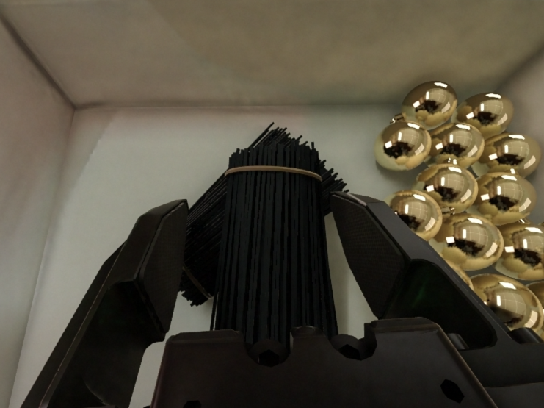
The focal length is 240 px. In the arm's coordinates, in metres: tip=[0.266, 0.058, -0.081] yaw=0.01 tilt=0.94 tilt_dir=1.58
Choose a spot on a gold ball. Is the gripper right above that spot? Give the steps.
Gold ball: at (436, 184)
Going straight down, the gripper lands at: (259, 208)
Gap right in the picture ≈ 0.099 m
Gap up in the picture ≈ 0.012 m
Picture right, in the arm's axes = (cos(yaw), sin(yaw)) = (cos(0.01), sin(0.01)) = (1.000, 0.010)
Picture up, in the arm's axes = (-sin(yaw), cos(yaw)) = (-0.010, 1.000)
Move = gap right * picture right + gap up * picture up = 0.099 * (1.000, 0.010) + 0.012 * (-0.010, 1.000) = (0.099, 0.013) m
New position = tip + move = (0.266, 0.058) + (0.099, 0.013) = (0.365, 0.071) m
Length of the move = sqrt(0.099^2 + 0.013^2) = 0.100 m
Lined up (within 0.02 m)? 0.100 >= 0.02, so no
